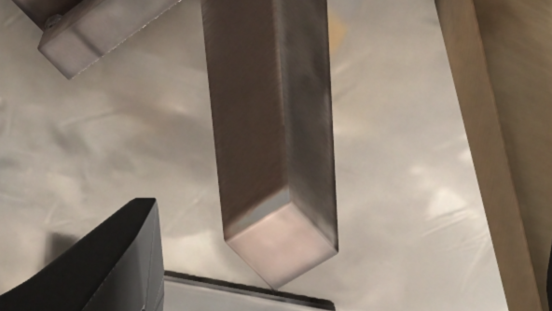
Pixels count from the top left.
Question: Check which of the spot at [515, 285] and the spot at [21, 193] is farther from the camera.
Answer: spot at [21, 193]

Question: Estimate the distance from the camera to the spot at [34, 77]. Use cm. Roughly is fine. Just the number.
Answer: 42

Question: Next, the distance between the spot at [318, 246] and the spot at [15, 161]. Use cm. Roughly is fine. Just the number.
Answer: 25

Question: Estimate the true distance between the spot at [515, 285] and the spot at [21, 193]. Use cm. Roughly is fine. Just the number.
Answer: 24

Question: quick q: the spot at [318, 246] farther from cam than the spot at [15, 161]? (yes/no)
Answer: no

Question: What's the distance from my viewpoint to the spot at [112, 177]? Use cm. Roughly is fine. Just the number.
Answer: 44

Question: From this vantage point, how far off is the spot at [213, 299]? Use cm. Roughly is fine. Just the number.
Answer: 47

